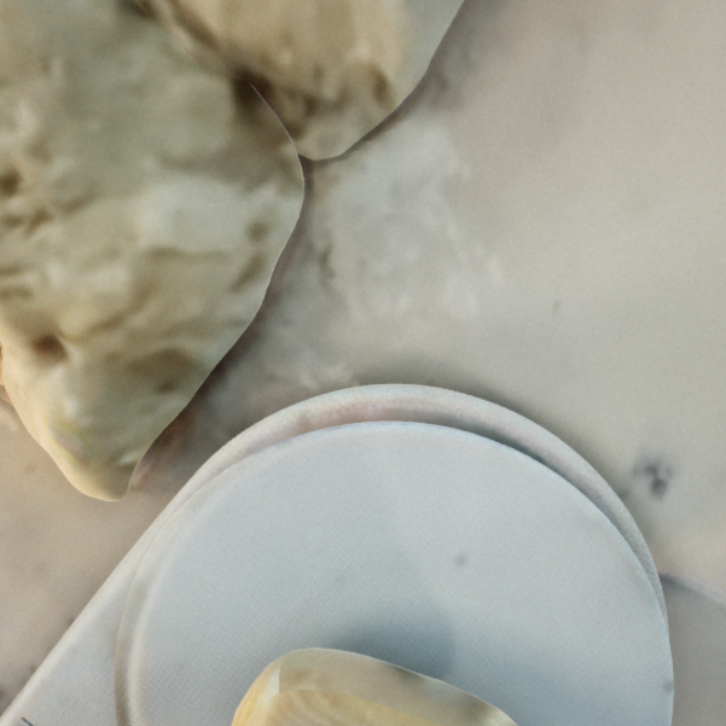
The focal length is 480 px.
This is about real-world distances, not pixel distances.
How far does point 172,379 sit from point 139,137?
0.062 m

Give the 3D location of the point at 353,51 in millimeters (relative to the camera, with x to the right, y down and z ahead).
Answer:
(-2, -81, 133)

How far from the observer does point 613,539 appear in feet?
0.385

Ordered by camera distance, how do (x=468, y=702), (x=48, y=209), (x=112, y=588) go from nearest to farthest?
(x=468, y=702) → (x=48, y=209) → (x=112, y=588)

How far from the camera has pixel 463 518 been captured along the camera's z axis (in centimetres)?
11.8

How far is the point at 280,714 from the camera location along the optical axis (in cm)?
8.3

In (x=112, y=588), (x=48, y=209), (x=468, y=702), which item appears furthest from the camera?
(x=112, y=588)

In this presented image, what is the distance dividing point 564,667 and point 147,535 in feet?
0.384

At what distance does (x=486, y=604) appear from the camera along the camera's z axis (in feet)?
0.386

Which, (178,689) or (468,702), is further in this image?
(178,689)

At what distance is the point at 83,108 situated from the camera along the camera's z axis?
0.116 meters

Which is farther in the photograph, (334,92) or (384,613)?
(334,92)

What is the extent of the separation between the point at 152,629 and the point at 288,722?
0.055 m

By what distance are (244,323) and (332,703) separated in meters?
0.103

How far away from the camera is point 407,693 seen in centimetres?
8.8

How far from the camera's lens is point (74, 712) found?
0.134 m

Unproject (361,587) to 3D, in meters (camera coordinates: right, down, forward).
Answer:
(0.000, 0.057, 0.118)

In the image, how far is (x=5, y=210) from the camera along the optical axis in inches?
4.34

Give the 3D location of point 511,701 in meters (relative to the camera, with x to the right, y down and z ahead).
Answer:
(0.038, 0.087, 0.117)

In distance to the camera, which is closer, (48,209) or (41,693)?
(48,209)

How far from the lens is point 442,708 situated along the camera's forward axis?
0.087m

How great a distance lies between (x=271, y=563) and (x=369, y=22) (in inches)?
5.46
